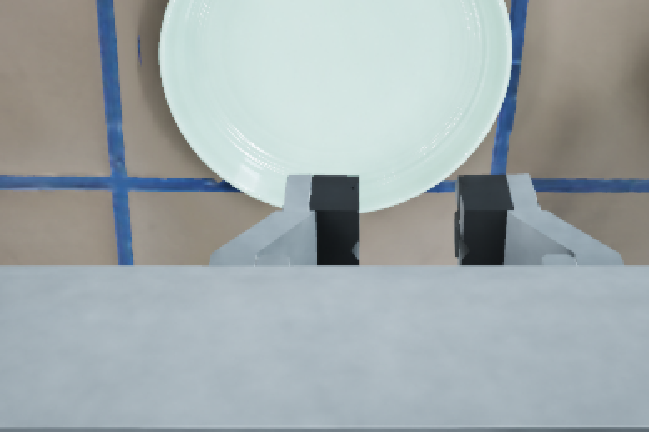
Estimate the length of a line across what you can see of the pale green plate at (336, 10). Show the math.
True span ≈ 19.9 cm
Edges: (160, 50), (512, 50)
Apparent span = 512 − 160 = 352 px
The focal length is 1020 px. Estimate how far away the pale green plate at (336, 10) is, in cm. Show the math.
Depth = focal length × true span ÷ apparent span = 1020 × 19.9 ÷ 352 = 57.7 cm
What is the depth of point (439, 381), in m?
0.134
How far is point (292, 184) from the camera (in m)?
0.200
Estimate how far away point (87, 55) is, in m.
0.590
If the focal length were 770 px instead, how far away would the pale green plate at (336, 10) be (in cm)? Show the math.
Depth = focal length × true span ÷ apparent span = 770 × 19.9 ÷ 352 = 43.5 cm
